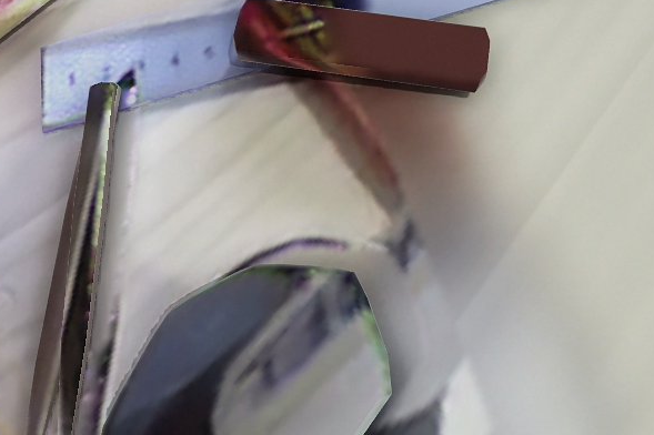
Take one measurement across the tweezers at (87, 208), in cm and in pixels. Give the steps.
Real size ≈ 8.5 cm
Opposite edges: (52, 410), (110, 82)
Size in the image = √((110 - 52)² + (410 - 82)²) = 333 px
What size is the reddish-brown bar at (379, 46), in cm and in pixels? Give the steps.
Real size ≈ 7.0 cm
Opposite edges: (235, 26), (488, 61)
Size in the image = √((488 - 235)² + (61 - 26)²) = 255 px
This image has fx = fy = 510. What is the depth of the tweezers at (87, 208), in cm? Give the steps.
Distance from the camera = focal length × real size / size in the image = 510 × 8.5 / 333 = 13.0 cm
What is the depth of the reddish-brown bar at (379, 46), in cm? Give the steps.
Distance from the camera = focal length × real size / size in the image = 510 × 7.0 / 255 = 14.0 cm
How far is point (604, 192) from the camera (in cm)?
13.4
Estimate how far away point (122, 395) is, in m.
0.11
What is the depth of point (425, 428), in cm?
11.7
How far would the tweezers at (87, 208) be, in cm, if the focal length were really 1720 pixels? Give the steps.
Distance from the camera = focal length × real size / size in the image = 1720 × 8.5 / 333 = 43.9 cm
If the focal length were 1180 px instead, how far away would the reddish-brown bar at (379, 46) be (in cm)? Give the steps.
Distance from the camera = focal length × real size / size in the image = 1180 × 7.0 / 255 = 32.4 cm
